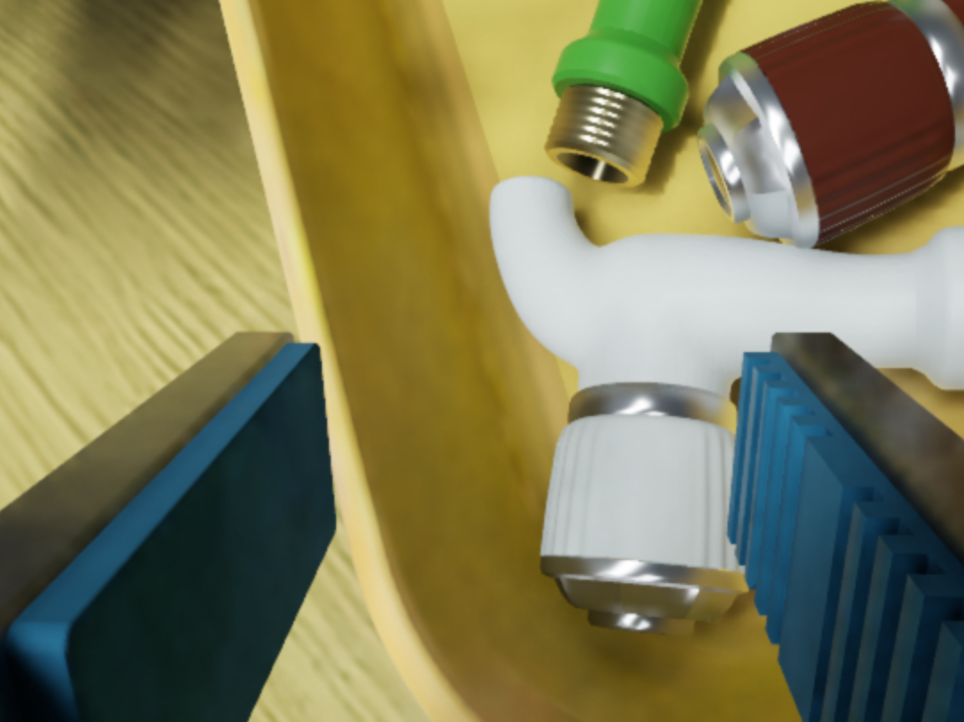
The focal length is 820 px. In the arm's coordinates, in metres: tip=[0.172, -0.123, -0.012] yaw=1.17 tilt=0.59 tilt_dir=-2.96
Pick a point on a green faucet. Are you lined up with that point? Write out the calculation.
Green faucet: pixel (642, 50)
Where the gripper would land: (639, 458)
Error right in the image ≈ -0.001 m
Error up in the image ≈ 0.074 m
Image right, in the arm's axes = (cos(yaw), sin(yaw)) = (cos(1.17), sin(1.17)) = (0.390, 0.921)
Image up, in the arm's axes = (-sin(yaw), cos(yaw)) = (-0.921, 0.390)
Move = error right × image right + error up × image up = -0.001 × (0.390, 0.921) + 0.074 × (-0.921, 0.390) = (-0.069, 0.028) m
Goal = tip + move = (0.172, -0.123) + (-0.069, 0.028) = (0.103, -0.095) m
Length of the move = √((-0.069)² + 0.028²) = 0.074 m
Lined up (within 0.02 m)? 0.074 ≥ 0.02, so no
